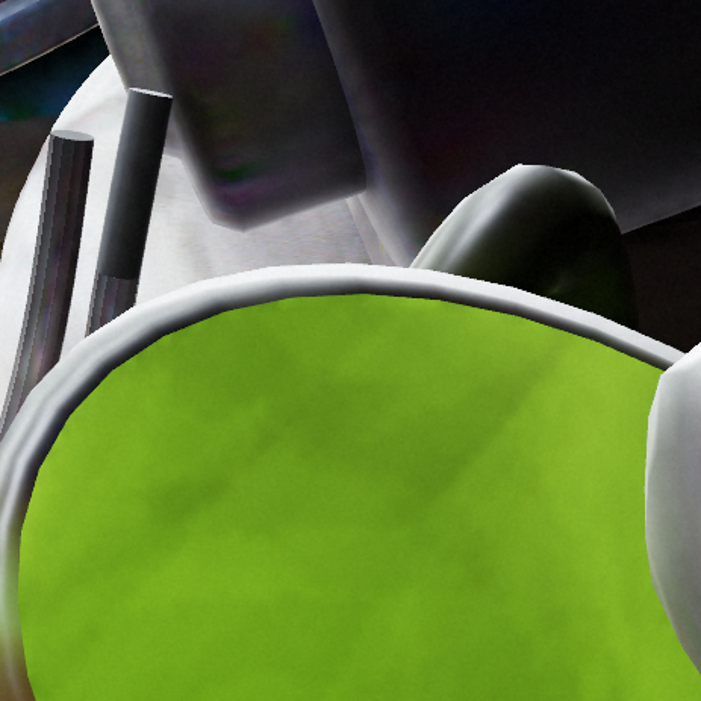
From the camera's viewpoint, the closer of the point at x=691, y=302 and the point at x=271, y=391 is the point at x=271, y=391.
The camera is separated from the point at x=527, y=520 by 17.4 in.
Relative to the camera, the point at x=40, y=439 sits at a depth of 15.3 in.
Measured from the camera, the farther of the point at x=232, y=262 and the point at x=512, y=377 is the point at x=232, y=262.
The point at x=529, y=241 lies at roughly 17.7 in from the camera.
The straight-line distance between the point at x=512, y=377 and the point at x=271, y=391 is 1.0 in.
